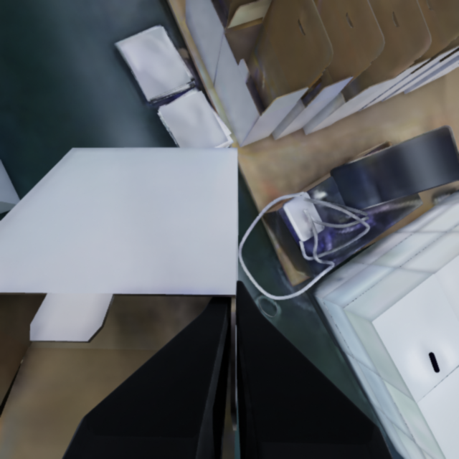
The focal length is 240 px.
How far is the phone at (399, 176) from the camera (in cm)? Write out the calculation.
True span ≈ 7.1 cm
Endpoints: (389, 146), (406, 196)
Apparent span = √((406 − 389)² + (196 − 146)²) = 53 px
Distance = focal length × true span ÷ apparent span = 240 × 7.1 ÷ 53 = 32.2 cm
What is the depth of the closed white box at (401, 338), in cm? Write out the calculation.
True span ≈ 11.2 cm
Endpoints: (369, 356), (452, 310)
Apparent span = √((452 − 369)² + (356 − 310)²) = 95 px
Distance = focal length × true span ÷ apparent span = 240 × 11.2 ÷ 95 = 28.3 cm
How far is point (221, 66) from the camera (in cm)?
32.7
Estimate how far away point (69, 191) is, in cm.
12.2
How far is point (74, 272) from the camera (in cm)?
8.7
